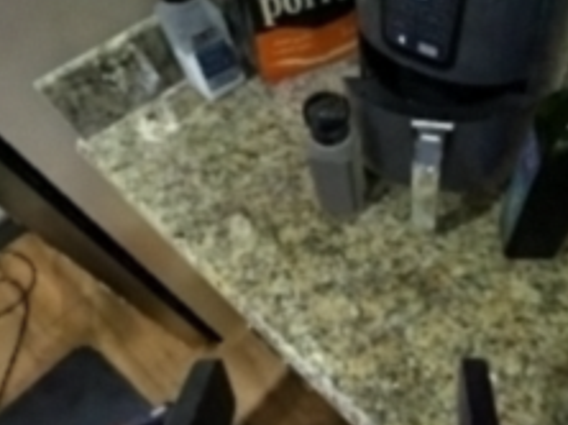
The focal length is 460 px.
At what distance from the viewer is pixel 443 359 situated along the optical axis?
500 mm

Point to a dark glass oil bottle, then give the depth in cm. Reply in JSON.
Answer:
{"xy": [538, 218], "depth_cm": 46.1}

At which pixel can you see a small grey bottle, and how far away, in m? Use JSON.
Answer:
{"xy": [344, 167], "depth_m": 0.560}

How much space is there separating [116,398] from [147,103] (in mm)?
466

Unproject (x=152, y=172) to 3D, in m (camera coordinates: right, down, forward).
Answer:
(-0.177, -0.051, 0.767)

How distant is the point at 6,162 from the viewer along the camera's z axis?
2.729ft

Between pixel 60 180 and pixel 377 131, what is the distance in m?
0.550

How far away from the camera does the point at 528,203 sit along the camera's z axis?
0.447 meters

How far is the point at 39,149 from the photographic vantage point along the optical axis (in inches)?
32.11

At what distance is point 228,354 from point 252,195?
0.986m

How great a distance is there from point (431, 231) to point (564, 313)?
0.670 ft

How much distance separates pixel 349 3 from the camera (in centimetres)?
73.9

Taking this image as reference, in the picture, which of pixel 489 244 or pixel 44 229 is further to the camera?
pixel 44 229

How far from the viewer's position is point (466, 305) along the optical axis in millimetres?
529

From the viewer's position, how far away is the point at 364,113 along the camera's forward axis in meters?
0.559

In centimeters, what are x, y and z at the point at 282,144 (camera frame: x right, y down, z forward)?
(1.3, -9.9, 74.6)

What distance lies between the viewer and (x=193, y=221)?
69.9 centimetres
